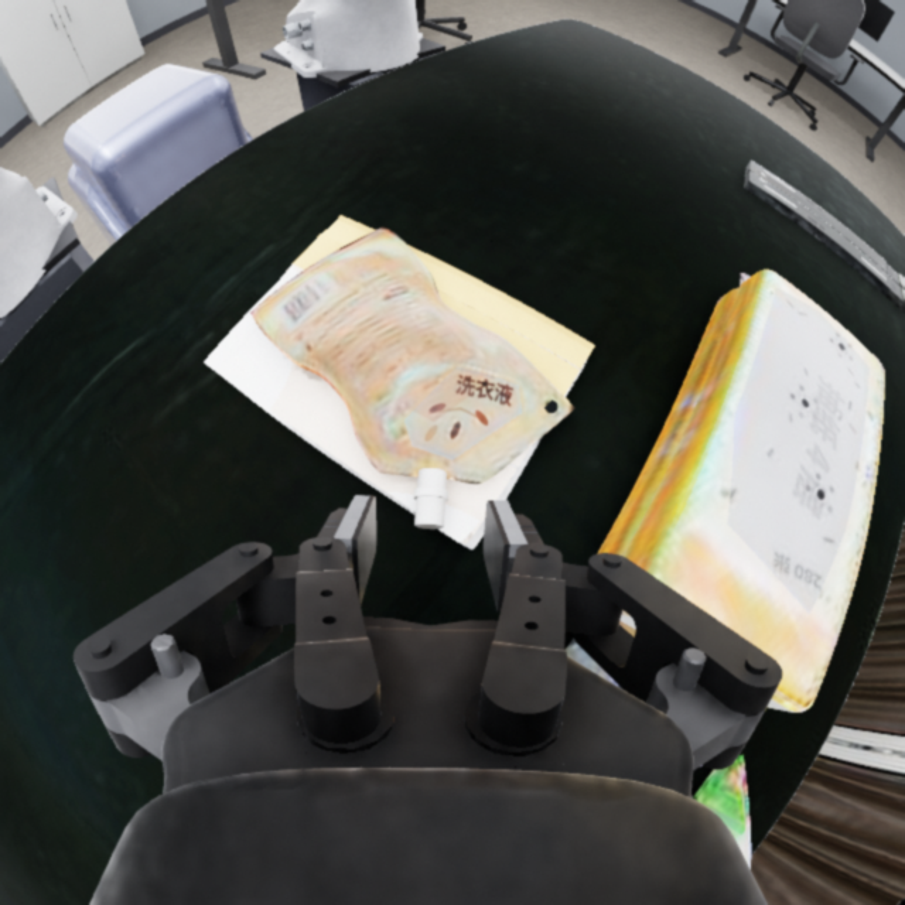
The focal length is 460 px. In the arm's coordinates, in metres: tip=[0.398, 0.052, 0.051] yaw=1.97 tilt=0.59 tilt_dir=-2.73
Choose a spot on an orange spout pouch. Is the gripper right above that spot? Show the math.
Orange spout pouch: at (400, 342)
Where the gripper would land: (430, 558)
Offset right in the image ≈ -0.020 m
Offset up in the image ≈ 0.114 m
Image right, in the arm's axes = (cos(yaw), sin(yaw)) = (cos(1.97), sin(1.97)) = (-0.389, 0.921)
Image up, in the arm's axes = (-sin(yaw), cos(yaw)) = (-0.921, -0.389)
Move = offset right × image right + offset up × image up = -0.020 × (-0.389, 0.921) + 0.114 × (-0.921, -0.389) = (-0.097, -0.063) m
New position = tip + move = (0.398, 0.052) + (-0.097, -0.063) = (0.301, -0.011) m
Distance to move = √((-0.097)² + (-0.063)²) = 0.116 m
Lined up (within 0.02 m)? 0.116 ≥ 0.02, so no
